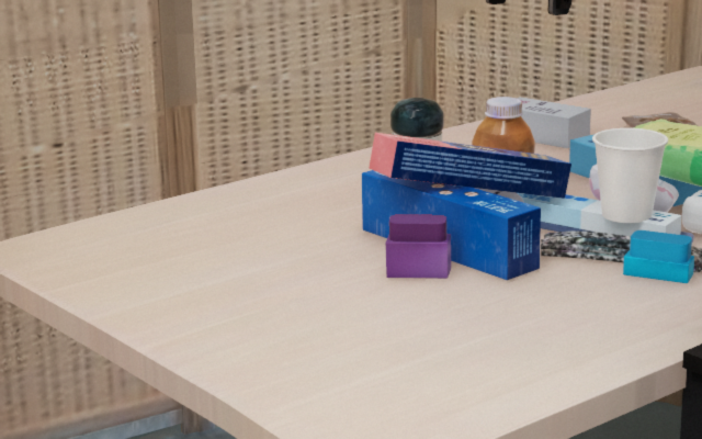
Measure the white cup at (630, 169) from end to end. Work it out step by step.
Physical size ≈ 10.4 cm
Opposite edges: (630, 128), (630, 222)
Apparent size = 222 - 128 = 94 px
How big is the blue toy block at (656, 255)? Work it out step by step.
Physical size ≈ 6.5 cm
Opposite edges: (627, 252), (694, 260)
Apparent size = √((694 - 627)² + (260 - 252)²) = 67 px
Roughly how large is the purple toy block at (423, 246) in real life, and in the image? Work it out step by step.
Physical size ≈ 6.4 cm
Opposite edges: (386, 246), (450, 246)
Apparent size = 450 - 386 = 64 px
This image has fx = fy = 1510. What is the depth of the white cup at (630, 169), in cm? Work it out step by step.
Depth = focal length · physical size / apparent size = 1510 · 10.4 / 94 = 167.1 cm
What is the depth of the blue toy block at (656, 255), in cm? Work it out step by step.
Depth = focal length · physical size / apparent size = 1510 · 6.5 / 67 = 146.5 cm
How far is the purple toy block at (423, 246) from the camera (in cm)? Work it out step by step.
Depth = focal length · physical size / apparent size = 1510 · 6.4 / 64 = 151.0 cm
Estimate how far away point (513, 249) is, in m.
1.496
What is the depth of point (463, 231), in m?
1.531
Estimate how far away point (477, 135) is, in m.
1.722
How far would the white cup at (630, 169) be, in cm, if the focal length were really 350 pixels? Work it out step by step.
Depth = focal length · physical size / apparent size = 350 · 10.4 / 94 = 38.7 cm
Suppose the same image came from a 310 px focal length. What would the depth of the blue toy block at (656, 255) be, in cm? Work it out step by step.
Depth = focal length · physical size / apparent size = 310 · 6.5 / 67 = 30.1 cm
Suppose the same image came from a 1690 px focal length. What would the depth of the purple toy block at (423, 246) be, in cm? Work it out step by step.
Depth = focal length · physical size / apparent size = 1690 · 6.4 / 64 = 169.0 cm
